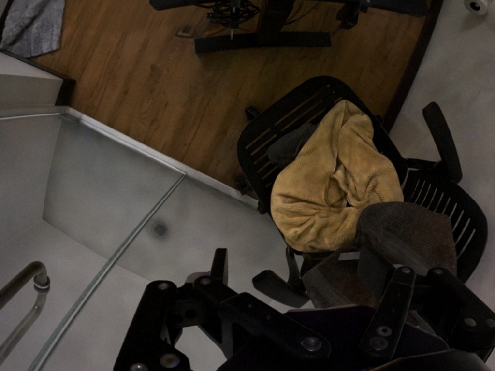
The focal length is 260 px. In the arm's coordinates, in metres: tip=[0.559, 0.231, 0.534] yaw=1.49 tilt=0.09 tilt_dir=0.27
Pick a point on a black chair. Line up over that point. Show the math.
Black chair: pixel (290, 293)
Spot straight below the gripper: (251, 147)
Error right in the image ≈ 0.079 m
Error up in the image ≈ -0.288 m
Image right, in the arm's axes = (cos(yaw), sin(yaw)) = (cos(1.49), sin(1.49)) = (0.081, 0.997)
Image up, in the arm's axes = (-sin(yaw), cos(yaw)) = (-0.997, 0.081)
Move = error right · image right + error up · image up = 0.079 · (0.081, 0.997) + (-0.288) · (-0.997, 0.081) = (0.294, 0.055) m
New position = tip + move = (0.559, 0.231) + (0.294, 0.055) = (0.853, 0.286) m
Length of the move = √(0.294² + 0.055²) = 0.299 m
Lined up before the move (within 0.02 m)? 0.299 ≥ 0.02, so no
